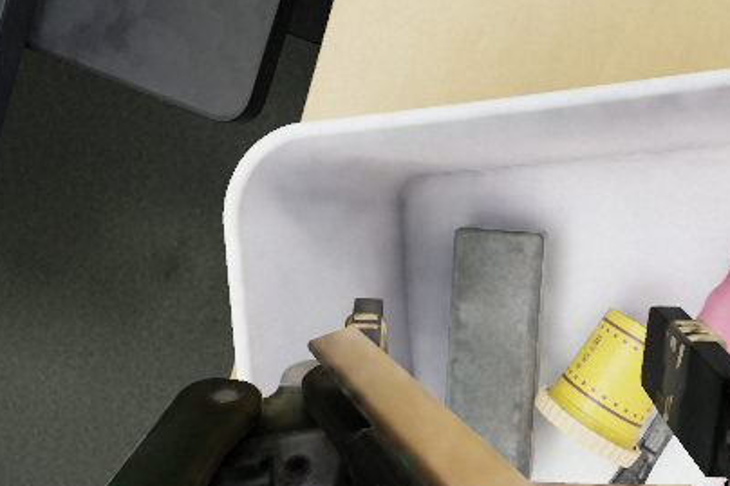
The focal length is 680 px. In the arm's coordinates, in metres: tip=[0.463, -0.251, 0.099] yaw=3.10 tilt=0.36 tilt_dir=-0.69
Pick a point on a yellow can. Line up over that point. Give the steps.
Yellow can: at (609, 349)
Where the gripper would land: (555, 258)
Offset right in the image ≈ 0.026 m
Offset up in the image ≈ -0.034 m
Image right, in the arm's axes = (cos(yaw), sin(yaw)) = (cos(3.10), sin(3.10)) = (-0.999, 0.042)
Image up, in the arm's axes = (-sin(yaw), cos(yaw)) = (-0.042, -0.999)
Move = offset right × image right + offset up × image up = 0.026 × (-0.999, 0.042) + (-0.034) × (-0.042, -0.999) = (-0.025, 0.035) m
Goal = tip + move = (0.463, -0.251) + (-0.025, 0.035) = (0.438, -0.216) m
Distance to move = √((-0.025)² + 0.035²) = 0.043 m
Lined up before the move (within 0.02 m)? 0.043 ≥ 0.02, so no
